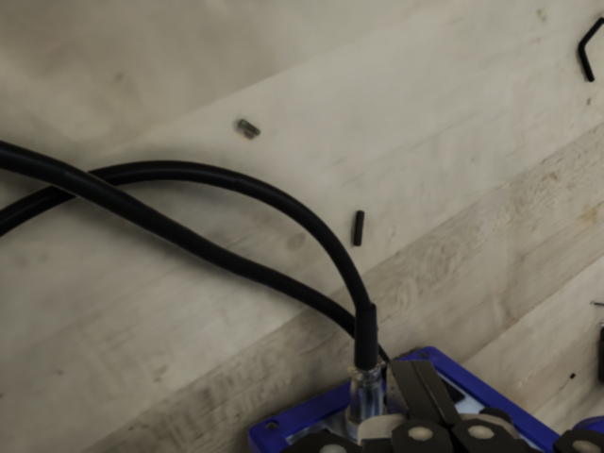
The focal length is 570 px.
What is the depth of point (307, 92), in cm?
19.0
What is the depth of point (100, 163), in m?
0.161
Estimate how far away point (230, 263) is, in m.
0.185
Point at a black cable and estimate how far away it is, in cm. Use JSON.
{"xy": [159, 222], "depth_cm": 16.1}
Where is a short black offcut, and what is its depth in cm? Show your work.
Pixel: (358, 239)
Endpoints: (357, 246), (360, 210)
Size in pixels = sqrt((360 - 357)^2 + (246 - 210)^2) = 36 px
Actual size ≈ 1.5 cm
Depth = focal length * actual size / size in pixels = 570 * 1.5 / 36 = 23.8 cm
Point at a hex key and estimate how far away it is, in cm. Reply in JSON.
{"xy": [598, 22], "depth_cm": 26.0}
